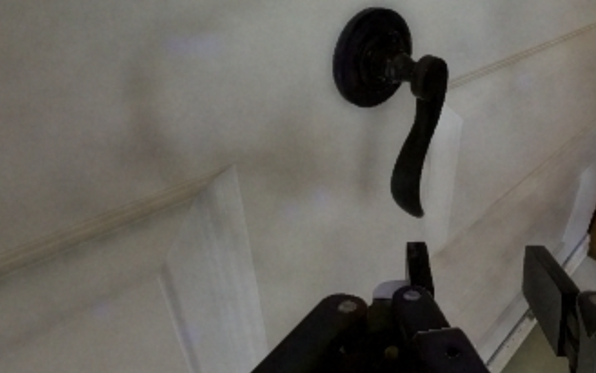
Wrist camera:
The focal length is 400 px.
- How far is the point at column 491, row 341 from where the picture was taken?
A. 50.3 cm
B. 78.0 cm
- B.
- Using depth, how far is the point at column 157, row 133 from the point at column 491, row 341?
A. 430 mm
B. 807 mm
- B.
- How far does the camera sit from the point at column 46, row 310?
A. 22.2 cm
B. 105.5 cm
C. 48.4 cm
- A.
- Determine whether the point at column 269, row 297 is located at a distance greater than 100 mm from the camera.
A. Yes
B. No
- A.
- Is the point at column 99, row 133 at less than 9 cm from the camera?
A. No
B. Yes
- A.
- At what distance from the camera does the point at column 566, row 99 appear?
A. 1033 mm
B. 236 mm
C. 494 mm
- C.
